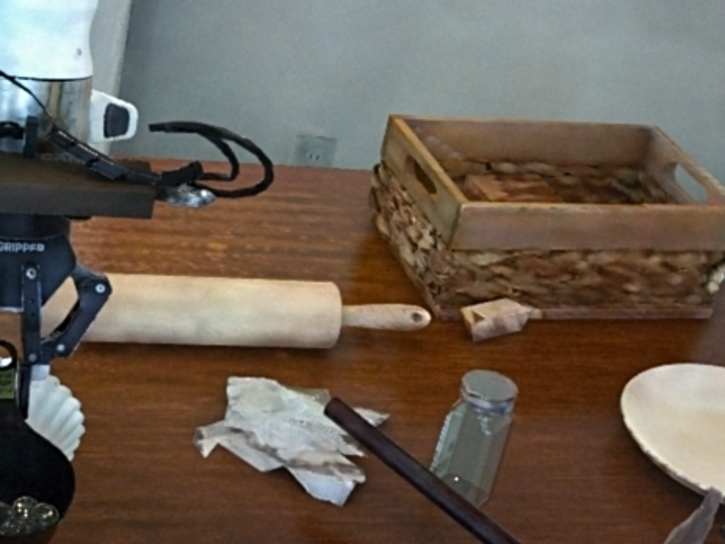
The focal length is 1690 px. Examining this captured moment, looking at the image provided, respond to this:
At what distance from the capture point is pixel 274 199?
1.747 metres

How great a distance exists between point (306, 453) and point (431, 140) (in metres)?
0.483

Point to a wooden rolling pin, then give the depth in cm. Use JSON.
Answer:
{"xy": [313, 304], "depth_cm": 146.9}

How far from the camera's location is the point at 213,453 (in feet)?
4.371

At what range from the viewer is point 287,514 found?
1284mm

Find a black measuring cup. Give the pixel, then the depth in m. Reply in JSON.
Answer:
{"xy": [8, 477], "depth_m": 1.078}

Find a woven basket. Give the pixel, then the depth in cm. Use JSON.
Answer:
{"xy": [661, 242], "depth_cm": 165.1}

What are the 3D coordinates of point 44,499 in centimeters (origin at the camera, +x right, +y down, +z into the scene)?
(-20.5, 14.7, 107.7)

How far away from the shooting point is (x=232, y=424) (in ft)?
4.355

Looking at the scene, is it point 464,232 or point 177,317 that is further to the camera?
point 464,232

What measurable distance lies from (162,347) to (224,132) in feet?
1.669

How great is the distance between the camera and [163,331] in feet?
4.687

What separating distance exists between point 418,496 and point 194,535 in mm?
199

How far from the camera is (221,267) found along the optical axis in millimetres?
1599

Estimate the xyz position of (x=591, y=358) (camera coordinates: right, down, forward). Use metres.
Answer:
(0.212, 0.081, 1.597)

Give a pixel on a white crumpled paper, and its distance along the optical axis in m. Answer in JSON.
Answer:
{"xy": [252, 431], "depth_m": 1.321}

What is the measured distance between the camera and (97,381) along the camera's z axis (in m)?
1.386

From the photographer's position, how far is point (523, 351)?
1580mm

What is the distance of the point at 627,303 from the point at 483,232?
19.9cm
